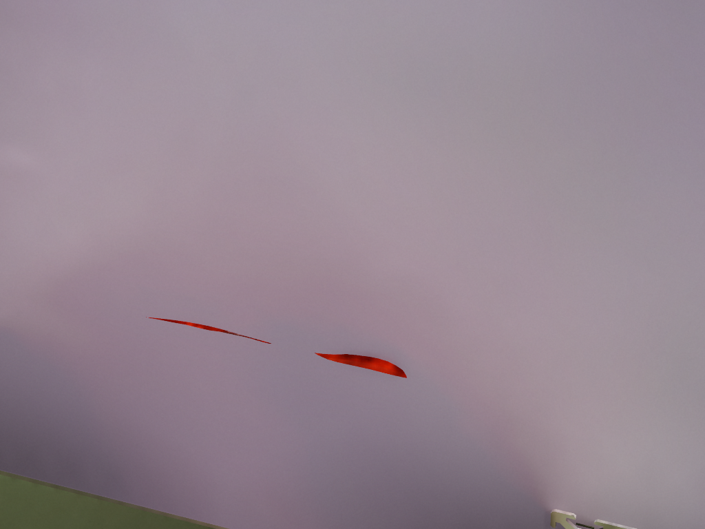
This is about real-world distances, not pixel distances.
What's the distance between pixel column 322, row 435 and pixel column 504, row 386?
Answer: Roughly 4.0 inches
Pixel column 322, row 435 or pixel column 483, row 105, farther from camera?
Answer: Pixel column 322, row 435
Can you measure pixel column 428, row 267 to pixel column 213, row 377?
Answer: Roughly 5.5 inches
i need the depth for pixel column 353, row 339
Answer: Roughly 37.6 inches
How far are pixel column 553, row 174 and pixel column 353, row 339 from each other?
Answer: Roughly 5.6 inches
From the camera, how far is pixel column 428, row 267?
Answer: Roughly 35.8 inches
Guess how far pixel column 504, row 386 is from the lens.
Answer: Roughly 37.1 inches
